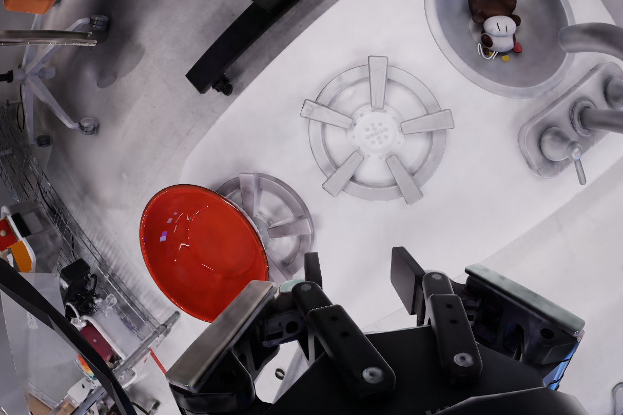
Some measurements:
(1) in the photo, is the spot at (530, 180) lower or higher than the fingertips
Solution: The spot at (530, 180) is higher in the photo.
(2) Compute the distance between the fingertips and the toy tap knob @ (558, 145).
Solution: Roughly 209 mm.
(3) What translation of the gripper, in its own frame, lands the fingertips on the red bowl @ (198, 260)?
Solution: The fingertips will meet the red bowl @ (198, 260) after a gripper-frame move of 150 mm to the left, 81 mm down and 181 mm forward.
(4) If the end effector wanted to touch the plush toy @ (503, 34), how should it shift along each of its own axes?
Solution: Using the gripper's own axes, the move from the fingertips to the plush toy @ (503, 34) is 177 mm to the right, 189 mm up and 116 mm forward.
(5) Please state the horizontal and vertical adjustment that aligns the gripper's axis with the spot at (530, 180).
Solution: I'd say 202 mm to the right and 41 mm up.
